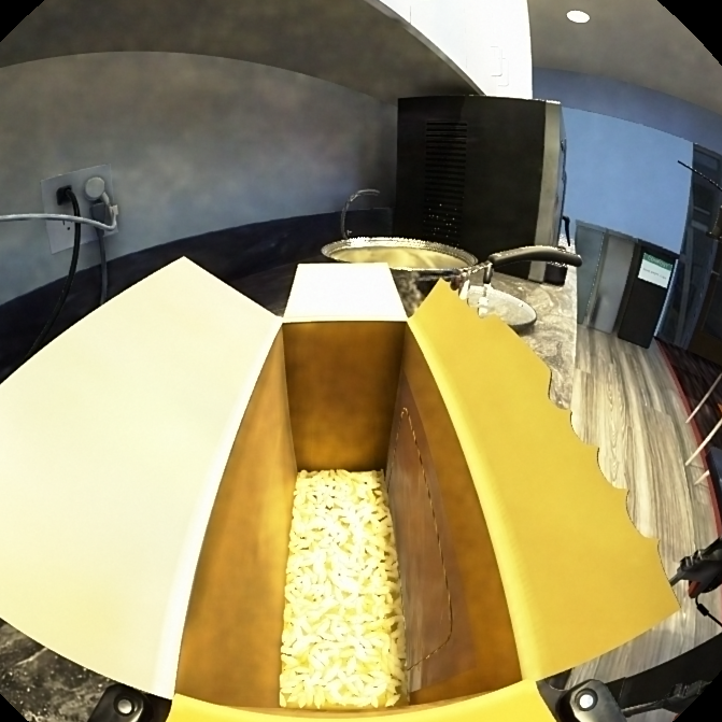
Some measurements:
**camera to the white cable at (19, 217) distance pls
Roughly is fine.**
The camera sees the white cable at (19, 217) at a depth of 19 cm.

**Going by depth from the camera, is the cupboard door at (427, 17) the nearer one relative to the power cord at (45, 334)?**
No.

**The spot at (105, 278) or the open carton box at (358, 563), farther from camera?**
Of the spot at (105, 278) and the open carton box at (358, 563), the more remote from the camera is the spot at (105, 278).

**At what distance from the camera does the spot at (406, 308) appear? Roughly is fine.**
The z-distance from the camera to the spot at (406, 308) is 31 cm.

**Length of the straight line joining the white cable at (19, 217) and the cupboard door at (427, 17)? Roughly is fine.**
A straight line from the white cable at (19, 217) to the cupboard door at (427, 17) would be 65 cm long.

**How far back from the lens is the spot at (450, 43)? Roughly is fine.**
Looking through the camera, the spot at (450, 43) is about 41 cm away.

